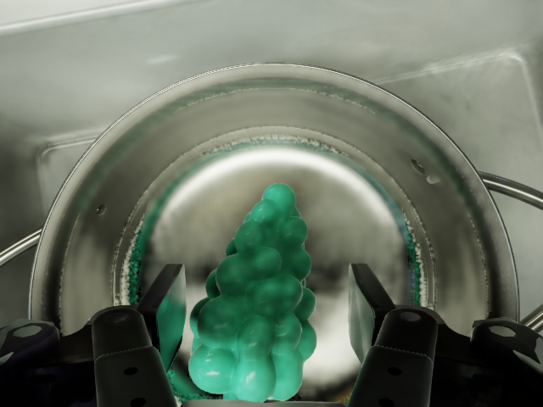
[request] Depth reading at the point at (485,227)?
A. 7 centimeters
B. 3 centimeters
C. 12 centimeters
[reply] C
[request] How far does the camera sit from the point at (381,292)?
A. 13 centimeters
B. 8 centimeters
C. 6 centimeters
[reply] A
[request] At what distance from the camera does the point at (96,237) appear?
A. 37 centimeters
B. 15 centimeters
C. 23 centimeters
[reply] B
